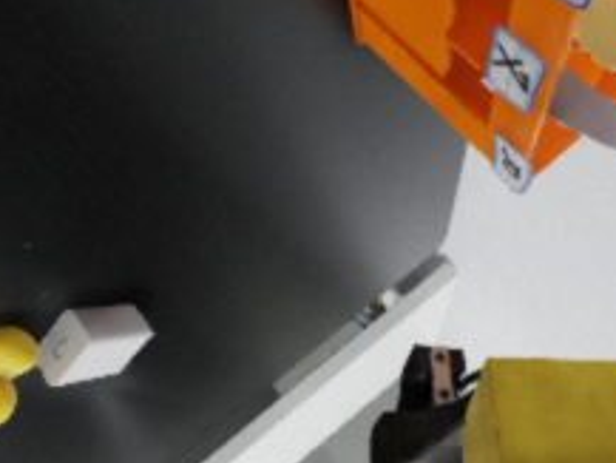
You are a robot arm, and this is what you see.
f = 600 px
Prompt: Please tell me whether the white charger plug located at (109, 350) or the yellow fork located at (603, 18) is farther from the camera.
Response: the white charger plug

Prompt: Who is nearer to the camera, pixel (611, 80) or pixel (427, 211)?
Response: pixel (611, 80)

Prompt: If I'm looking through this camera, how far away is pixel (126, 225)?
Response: 341 mm

